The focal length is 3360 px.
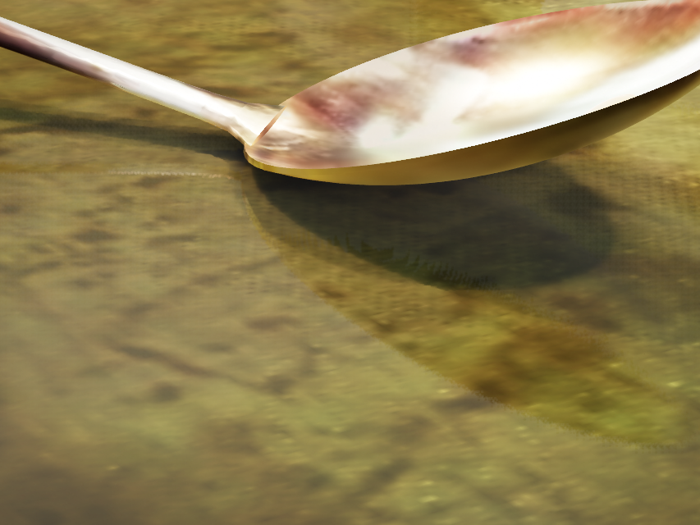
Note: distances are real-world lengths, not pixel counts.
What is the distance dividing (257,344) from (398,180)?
53mm

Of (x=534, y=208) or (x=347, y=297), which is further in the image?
(x=534, y=208)

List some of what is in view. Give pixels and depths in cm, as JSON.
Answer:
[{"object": "serving spoon", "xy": [386, 109], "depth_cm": 62.6}]

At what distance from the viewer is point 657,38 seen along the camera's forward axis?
611mm

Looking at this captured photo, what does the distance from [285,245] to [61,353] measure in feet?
0.194

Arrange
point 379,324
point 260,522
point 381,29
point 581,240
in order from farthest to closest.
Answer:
point 381,29 > point 581,240 > point 379,324 > point 260,522

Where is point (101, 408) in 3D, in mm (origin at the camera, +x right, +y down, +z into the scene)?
(-38, 22, 515)

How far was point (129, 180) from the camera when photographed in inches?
23.56

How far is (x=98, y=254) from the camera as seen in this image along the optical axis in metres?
0.568

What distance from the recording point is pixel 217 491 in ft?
1.619

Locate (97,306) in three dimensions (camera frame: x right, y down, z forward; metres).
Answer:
(-0.041, 0.007, 0.549)

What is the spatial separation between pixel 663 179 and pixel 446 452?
0.406ft

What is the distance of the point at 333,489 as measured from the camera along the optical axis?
0.497m

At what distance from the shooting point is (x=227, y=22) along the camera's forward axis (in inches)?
26.66

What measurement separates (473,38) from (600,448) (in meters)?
0.139

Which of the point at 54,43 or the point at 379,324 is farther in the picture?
the point at 54,43

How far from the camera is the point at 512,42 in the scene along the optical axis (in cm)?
63.1

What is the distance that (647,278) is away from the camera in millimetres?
576
